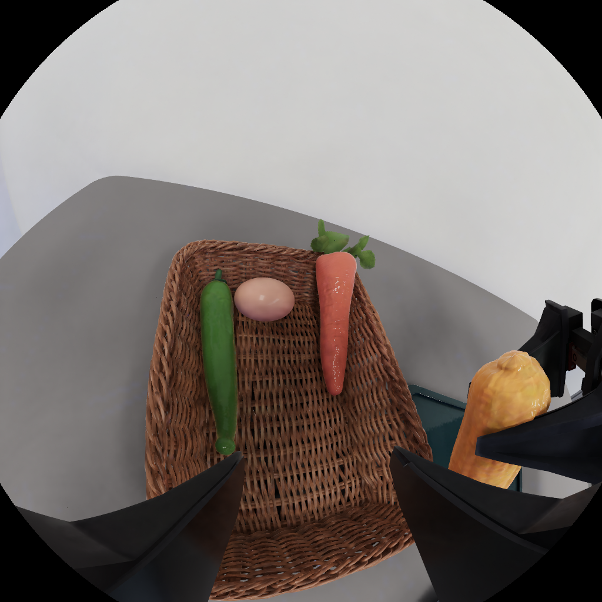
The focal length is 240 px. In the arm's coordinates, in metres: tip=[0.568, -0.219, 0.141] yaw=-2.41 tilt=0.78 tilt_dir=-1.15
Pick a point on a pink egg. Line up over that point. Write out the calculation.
Pink egg: at (261, 292)
Going straight down, the gripper lands at: (268, 473)
Offset right in the image ≈ -0.022 m
Offset up in the image ≈ 0.149 m
Image right, in the arm's axes = (cos(yaw), sin(yaw)) = (cos(-2.41), sin(-2.41)) = (-0.744, -0.668)
Image up, in the arm's axes = (-sin(yaw), cos(yaw)) = (0.668, -0.744)
Move = offset right × image right + offset up × image up = -0.022 × (-0.744, -0.668) + 0.149 × (0.668, -0.744) = (0.116, -0.096) m
Goal = tip + move = (0.568, -0.219) + (0.116, -0.096) = (0.684, -0.315) m
Length of the move = √(0.116² + (-0.096)²) = 0.151 m
Lined up before moving (within 0.02 m)? 0.151 ≥ 0.02, so no
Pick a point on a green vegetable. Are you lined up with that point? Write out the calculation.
Green vegetable: at (213, 348)
Going straight down, the gripper lands at: (268, 473)
Offset right in the image ≈ -0.054 m
Offset up in the image ≈ 0.091 m
Image right, in the arm's axes = (cos(yaw), sin(yaw)) = (cos(-2.41), sin(-2.41)) = (-0.744, -0.668)
Image up, in the arm's axes = (-sin(yaw), cos(yaw)) = (0.668, -0.744)
Move = offset right × image right + offset up × image up = -0.054 × (-0.744, -0.668) + 0.091 × (0.668, -0.744) = (0.101, -0.032) m
Goal = tip + move = (0.568, -0.219) + (0.101, -0.032) = (0.669, -0.251) m
Length of the move = √(0.101² + (-0.032)²) = 0.106 m
Lined up (within 0.02 m)? 0.106 ≥ 0.02, so no
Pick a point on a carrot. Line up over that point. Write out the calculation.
Carrot: at (343, 270)
Going straight down, the gripper lands at: (268, 473)
Offset right in the image ≈ 0.049 m
Offset up in the image ≈ 0.171 m
Image right, in the arm's axes = (cos(yaw), sin(yaw)) = (cos(-2.41), sin(-2.41)) = (-0.744, -0.668)
Image up, in the arm's axes = (-sin(yaw), cos(yaw)) = (0.668, -0.744)
Move = offset right × image right + offset up × image up = 0.049 × (-0.744, -0.668) + 0.171 × (0.668, -0.744) = (0.078, -0.160) m
Goal = tip + move = (0.568, -0.219) + (0.078, -0.160) = (0.646, -0.379) m
Length of the move = √(0.078² + (-0.160)²) = 0.178 m
Lined up before moving (within 0.02 m)? 0.178 ≥ 0.02, so no
